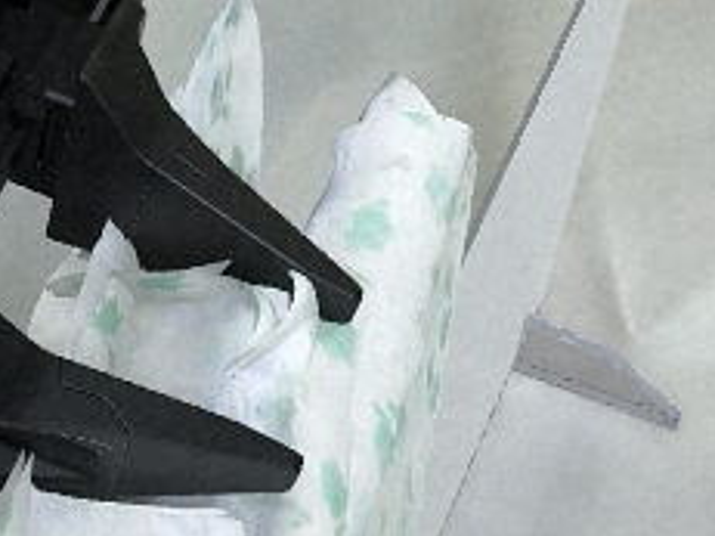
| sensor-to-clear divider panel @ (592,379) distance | 90.1 cm. |
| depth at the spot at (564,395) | 92.0 cm. |
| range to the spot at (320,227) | 36.2 cm. |
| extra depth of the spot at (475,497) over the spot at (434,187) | 50.2 cm. |
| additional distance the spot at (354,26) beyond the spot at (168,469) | 79.4 cm. |
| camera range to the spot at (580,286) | 96.6 cm. |
